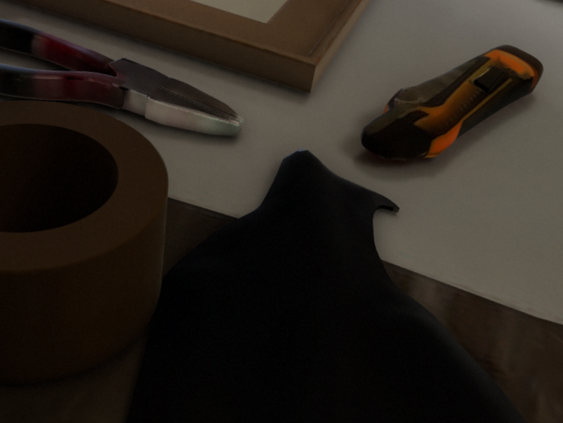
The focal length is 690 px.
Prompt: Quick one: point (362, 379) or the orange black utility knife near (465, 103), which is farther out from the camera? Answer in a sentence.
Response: I'd go with the orange black utility knife near (465, 103).

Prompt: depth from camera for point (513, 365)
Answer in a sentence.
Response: It's about 0.250 metres away.

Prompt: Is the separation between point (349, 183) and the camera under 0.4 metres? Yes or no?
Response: Yes.

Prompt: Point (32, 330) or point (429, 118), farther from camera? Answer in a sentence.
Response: It's point (429, 118).

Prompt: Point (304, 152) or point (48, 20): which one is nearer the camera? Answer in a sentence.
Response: Point (304, 152) sits closer.

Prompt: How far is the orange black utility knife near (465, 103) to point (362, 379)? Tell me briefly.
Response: Around 0.182 metres, point to point.

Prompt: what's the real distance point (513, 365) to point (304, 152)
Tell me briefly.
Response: Roughly 0.122 metres.

